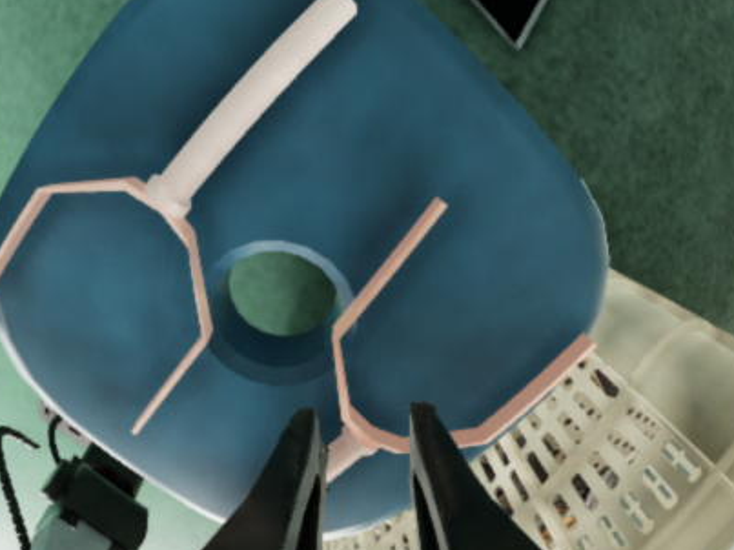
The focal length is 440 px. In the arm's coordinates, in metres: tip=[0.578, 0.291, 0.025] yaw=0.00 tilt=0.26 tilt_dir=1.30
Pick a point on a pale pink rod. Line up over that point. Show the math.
Pale pink rod: at (317, 17)
Where the gripper would land: (355, 360)
Offset right in the picture ≈ -0.004 m
Offset up in the picture ≈ 0.088 m
Picture right, in the arm's axes = (cos(yaw), sin(yaw)) = (cos(0.00), sin(0.00)) = (1.000, 0.000)
Picture up, in the arm's axes = (-sin(yaw), cos(yaw)) = (0.000, 1.000)
Move = offset right × picture right + offset up × picture up = -0.004 × (1.000, 0.000) + 0.088 × (0.000, 1.000) = (-0.004, 0.088) m
Target = tip + move = (0.578, 0.291) + (-0.004, 0.088) = (0.574, 0.379) m
Distance to move = √((-0.004)² + 0.088²) = 0.088 m
Lined up before the move (within 0.02 m)? 0.088 ≥ 0.02, so no
